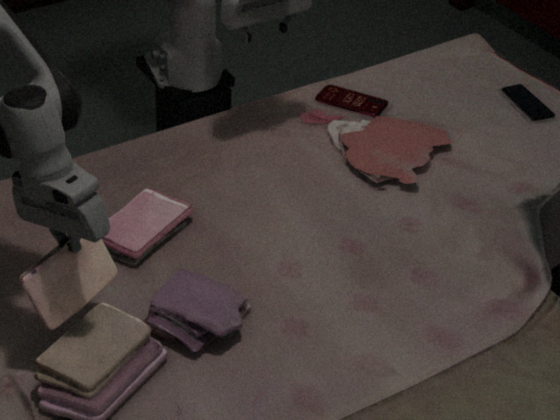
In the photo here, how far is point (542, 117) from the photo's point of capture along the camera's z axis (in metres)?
2.56

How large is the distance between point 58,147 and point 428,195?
92.0cm

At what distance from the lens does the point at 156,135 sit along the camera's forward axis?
2451mm

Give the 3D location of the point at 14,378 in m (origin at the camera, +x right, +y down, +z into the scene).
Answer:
(-0.469, 0.298, 1.864)

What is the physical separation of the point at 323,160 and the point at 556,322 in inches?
25.46

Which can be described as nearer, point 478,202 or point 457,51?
point 478,202

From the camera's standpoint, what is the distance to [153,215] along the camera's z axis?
7.095 feet

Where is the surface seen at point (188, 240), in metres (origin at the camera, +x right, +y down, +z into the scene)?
(-0.188, 0.063, 2.171)

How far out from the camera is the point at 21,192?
179.3cm

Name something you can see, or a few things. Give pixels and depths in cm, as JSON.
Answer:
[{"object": "folded cream cloth", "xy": [95, 340], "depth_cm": 184.1}, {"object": "folded lilac cloth", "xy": [187, 297], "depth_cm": 195.8}, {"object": "dark red slab", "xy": [329, 90], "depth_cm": 261.0}]

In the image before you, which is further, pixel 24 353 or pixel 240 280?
pixel 240 280

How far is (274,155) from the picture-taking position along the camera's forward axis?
7.911 ft

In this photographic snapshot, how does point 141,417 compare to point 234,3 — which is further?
point 234,3

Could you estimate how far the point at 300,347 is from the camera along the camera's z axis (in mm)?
1954

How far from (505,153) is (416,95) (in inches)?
11.43

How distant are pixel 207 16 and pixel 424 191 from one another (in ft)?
2.13

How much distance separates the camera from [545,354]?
197.4 cm

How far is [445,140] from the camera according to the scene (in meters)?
2.44
